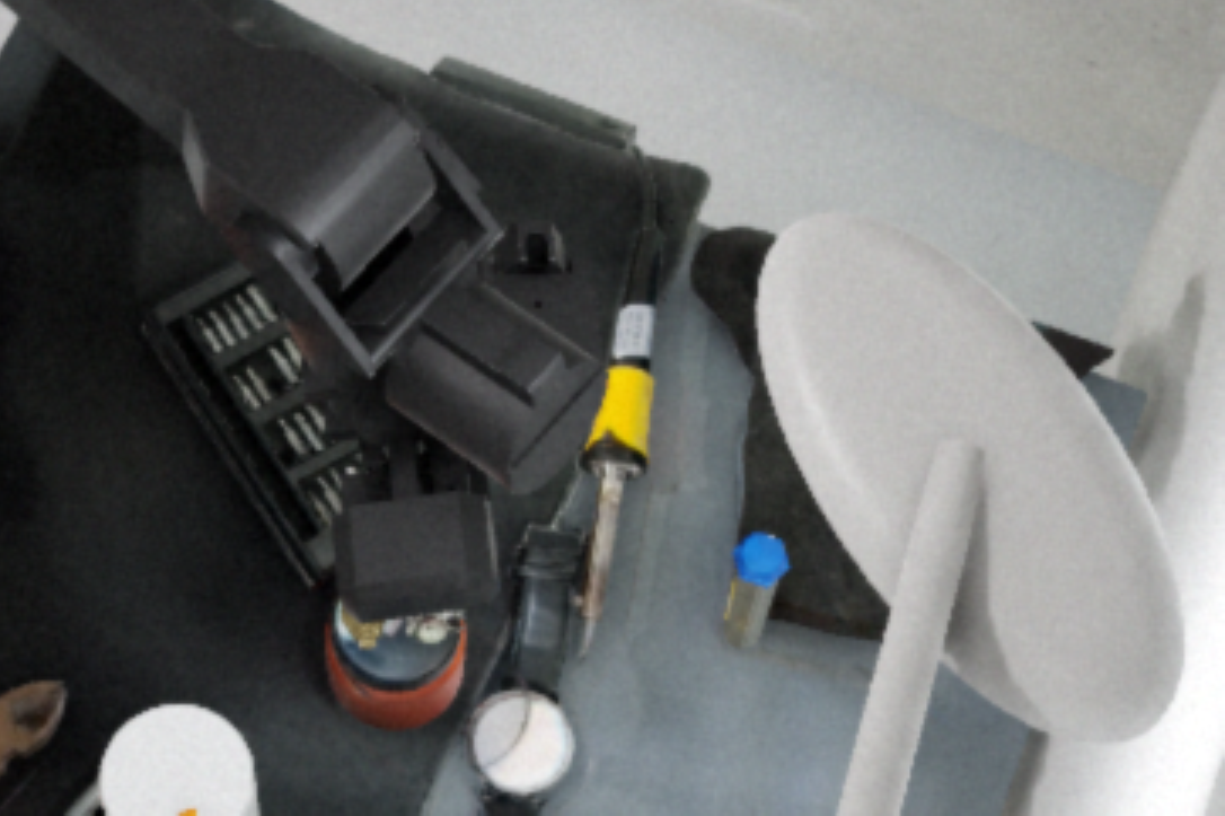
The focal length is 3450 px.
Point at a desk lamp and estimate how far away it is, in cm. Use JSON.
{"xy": [939, 411], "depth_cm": 86.9}
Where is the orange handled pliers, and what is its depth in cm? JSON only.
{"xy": [8, 719], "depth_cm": 152.8}
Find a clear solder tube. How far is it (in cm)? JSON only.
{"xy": [749, 628], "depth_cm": 152.9}
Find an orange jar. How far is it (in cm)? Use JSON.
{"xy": [350, 699], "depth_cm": 151.7}
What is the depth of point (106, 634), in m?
1.56
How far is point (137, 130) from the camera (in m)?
1.68
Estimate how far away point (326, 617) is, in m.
1.56
